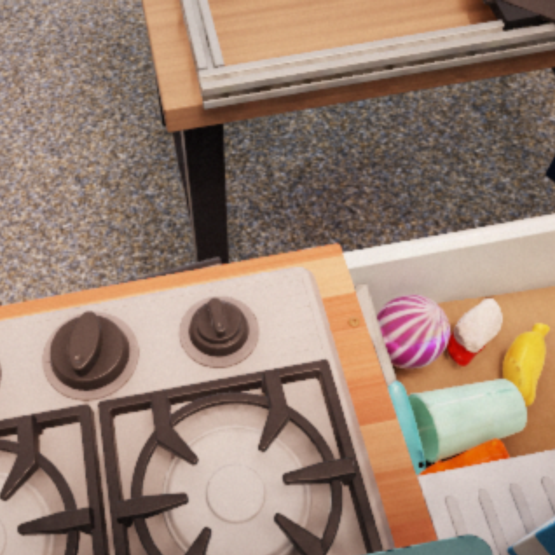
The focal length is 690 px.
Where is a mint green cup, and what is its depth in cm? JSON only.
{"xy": [468, 417], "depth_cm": 44.8}
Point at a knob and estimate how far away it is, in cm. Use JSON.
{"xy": [79, 346], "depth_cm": 40.1}
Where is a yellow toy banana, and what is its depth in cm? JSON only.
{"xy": [519, 360], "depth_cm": 48.6}
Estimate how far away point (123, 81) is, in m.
1.288
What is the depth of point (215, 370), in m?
0.413
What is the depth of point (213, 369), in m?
0.413
